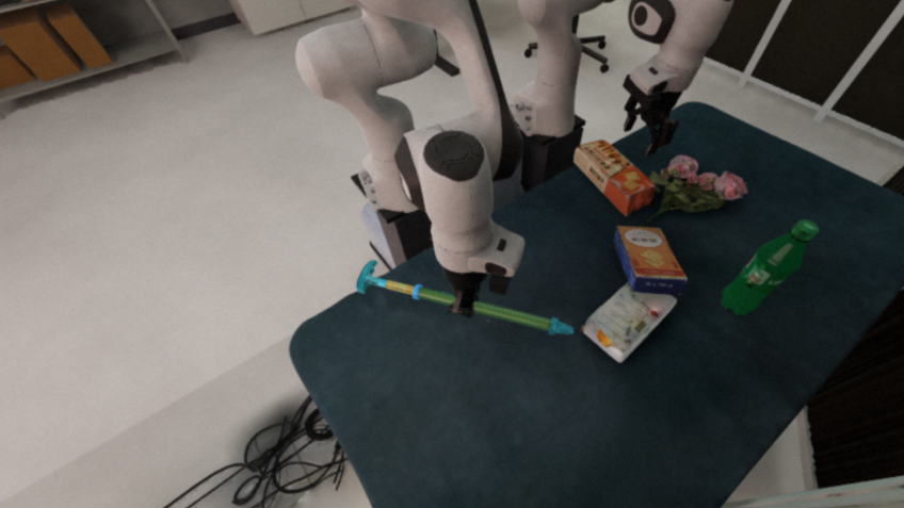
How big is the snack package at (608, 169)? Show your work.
Actual size ≈ 23.4 cm
Opposite edges: (582, 143), (644, 205)
Size in the image = √((644 − 582)² + (205 − 143)²) = 88 px
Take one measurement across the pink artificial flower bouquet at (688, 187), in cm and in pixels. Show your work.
Actual size ≈ 14.5 cm
Opposite edges: (681, 155), (694, 211)
Size in the image = √((694 − 681)² + (211 − 155)²) = 57 px
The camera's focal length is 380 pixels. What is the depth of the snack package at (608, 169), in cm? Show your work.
Depth = focal length × actual size / size in the image = 380 × 23.4 / 88 = 101.0 cm
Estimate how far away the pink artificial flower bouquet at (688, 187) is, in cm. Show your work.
Depth = focal length × actual size / size in the image = 380 × 14.5 / 57 = 96.7 cm
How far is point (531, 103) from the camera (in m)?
1.06
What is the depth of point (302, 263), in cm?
180.5
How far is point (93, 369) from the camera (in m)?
1.52
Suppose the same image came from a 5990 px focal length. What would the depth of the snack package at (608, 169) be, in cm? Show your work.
Depth = focal length × actual size / size in the image = 5990 × 23.4 / 88 = 1592.8 cm
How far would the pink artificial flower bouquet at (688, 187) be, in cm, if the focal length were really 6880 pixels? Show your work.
Depth = focal length × actual size / size in the image = 6880 × 14.5 / 57 = 1750.2 cm
